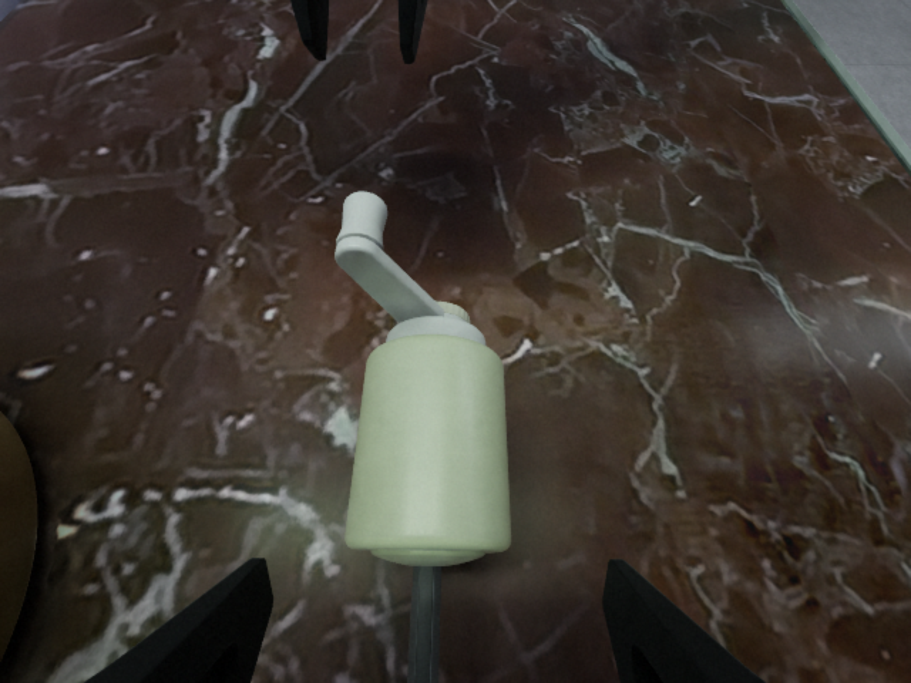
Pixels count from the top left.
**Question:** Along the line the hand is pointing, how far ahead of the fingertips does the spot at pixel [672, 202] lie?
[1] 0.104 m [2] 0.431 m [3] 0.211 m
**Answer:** 3

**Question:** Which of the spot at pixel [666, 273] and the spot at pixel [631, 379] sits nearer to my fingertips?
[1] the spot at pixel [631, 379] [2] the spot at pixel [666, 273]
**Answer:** 1

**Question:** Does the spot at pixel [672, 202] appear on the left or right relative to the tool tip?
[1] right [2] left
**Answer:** 1

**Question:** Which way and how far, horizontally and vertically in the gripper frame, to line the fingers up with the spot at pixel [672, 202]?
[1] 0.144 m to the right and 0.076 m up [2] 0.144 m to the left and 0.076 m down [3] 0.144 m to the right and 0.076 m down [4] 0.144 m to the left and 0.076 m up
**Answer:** 1

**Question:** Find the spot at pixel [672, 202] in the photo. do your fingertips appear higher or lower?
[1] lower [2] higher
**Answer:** 1

